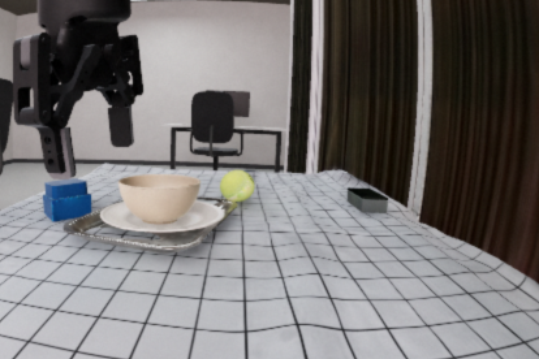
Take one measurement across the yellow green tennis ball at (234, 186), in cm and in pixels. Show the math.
Actual size: about 6.4 cm
Edge pixels: (220, 186), (254, 186)
Size in the image = 254 - 220 = 34 px
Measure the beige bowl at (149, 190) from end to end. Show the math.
Actual size: about 10.2 cm
Edge pixels: (122, 199), (196, 199)
Size in the image = 196 - 122 = 74 px
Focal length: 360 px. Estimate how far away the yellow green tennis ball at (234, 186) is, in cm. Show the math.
Depth = focal length * actual size / size in the image = 360 * 6.4 / 34 = 67.8 cm
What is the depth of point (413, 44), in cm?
63.0
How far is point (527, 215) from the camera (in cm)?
35.1
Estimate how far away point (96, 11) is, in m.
0.212
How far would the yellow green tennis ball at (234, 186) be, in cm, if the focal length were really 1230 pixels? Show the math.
Depth = focal length * actual size / size in the image = 1230 * 6.4 / 34 = 231.5 cm
